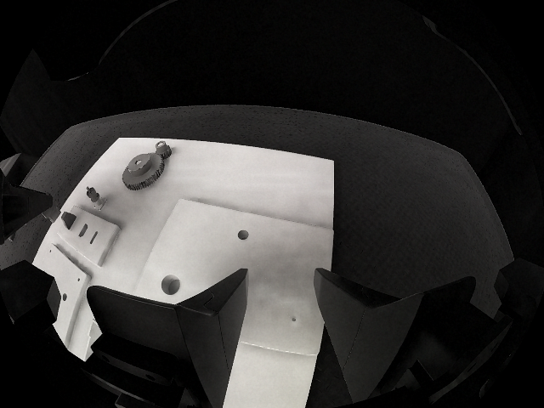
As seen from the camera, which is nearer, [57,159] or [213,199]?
[213,199]

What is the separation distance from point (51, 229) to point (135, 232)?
0.619 ft

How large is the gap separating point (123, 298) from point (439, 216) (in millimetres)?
314

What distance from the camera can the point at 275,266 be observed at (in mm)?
145

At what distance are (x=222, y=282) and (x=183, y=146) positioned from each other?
0.784 feet

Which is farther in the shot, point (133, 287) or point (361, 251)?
point (361, 251)

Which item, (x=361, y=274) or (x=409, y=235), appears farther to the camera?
(x=409, y=235)

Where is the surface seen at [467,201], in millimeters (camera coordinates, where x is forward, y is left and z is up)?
(222, -343, 4)

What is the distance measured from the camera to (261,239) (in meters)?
0.158

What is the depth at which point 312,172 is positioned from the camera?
227 mm

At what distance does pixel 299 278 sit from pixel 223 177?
14.0 cm

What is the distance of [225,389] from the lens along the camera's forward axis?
1.94 inches

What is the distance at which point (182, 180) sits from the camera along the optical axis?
0.704 feet

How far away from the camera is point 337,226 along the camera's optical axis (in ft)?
0.630

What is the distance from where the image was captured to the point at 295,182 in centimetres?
21.6

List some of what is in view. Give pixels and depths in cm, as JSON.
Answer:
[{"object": "large grey gear", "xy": [144, 169], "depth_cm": 20.4}]

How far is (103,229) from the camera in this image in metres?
0.160

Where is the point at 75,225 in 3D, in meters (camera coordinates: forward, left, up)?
(0.158, 0.248, -0.027)
